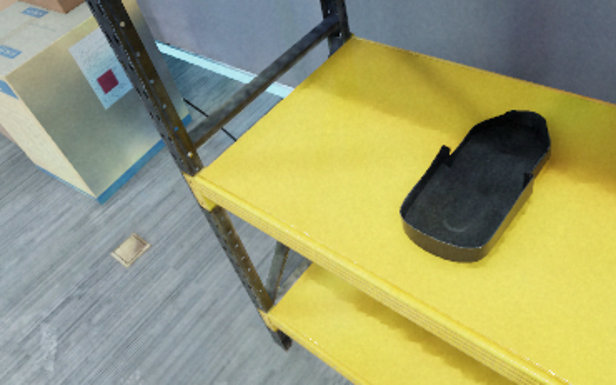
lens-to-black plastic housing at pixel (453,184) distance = 79.7 centimeters
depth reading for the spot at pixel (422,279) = 70.8 centimeters
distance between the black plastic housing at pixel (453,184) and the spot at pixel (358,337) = 58.5 centimeters
